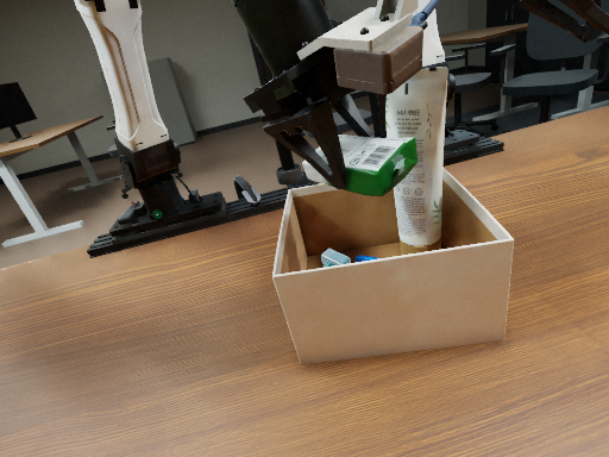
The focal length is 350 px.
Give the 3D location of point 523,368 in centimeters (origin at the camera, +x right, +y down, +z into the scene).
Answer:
(17.4, 11.1, 27.9)

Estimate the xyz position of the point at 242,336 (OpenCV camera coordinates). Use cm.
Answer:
(-6.7, 11.5, 37.6)

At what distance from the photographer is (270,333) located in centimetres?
37.0

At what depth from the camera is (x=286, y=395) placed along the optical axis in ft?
0.987

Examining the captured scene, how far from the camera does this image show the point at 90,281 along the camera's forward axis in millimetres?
553

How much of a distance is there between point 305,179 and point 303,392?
0.442m

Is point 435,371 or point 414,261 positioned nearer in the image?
point 414,261

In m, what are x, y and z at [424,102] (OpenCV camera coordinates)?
(0.116, -0.121, 0.341)

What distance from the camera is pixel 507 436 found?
0.238 m

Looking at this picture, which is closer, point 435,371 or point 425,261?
point 425,261

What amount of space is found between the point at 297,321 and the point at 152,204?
1.372 feet

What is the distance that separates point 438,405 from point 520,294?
15.4 cm

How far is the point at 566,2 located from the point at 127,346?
560 millimetres

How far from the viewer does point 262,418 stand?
28.7 cm

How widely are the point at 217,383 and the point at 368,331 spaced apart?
0.488 ft

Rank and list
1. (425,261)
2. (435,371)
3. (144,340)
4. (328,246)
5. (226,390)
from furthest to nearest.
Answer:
(328,246)
(144,340)
(226,390)
(435,371)
(425,261)

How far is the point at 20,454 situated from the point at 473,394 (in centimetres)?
38.1

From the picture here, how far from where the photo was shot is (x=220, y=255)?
0.543m

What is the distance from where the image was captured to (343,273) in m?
0.275

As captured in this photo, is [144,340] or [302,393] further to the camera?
[144,340]

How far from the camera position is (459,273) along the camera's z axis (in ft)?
0.894

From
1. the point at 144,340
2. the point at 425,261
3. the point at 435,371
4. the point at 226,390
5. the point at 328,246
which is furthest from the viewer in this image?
the point at 328,246

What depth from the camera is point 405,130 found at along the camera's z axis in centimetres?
36.2
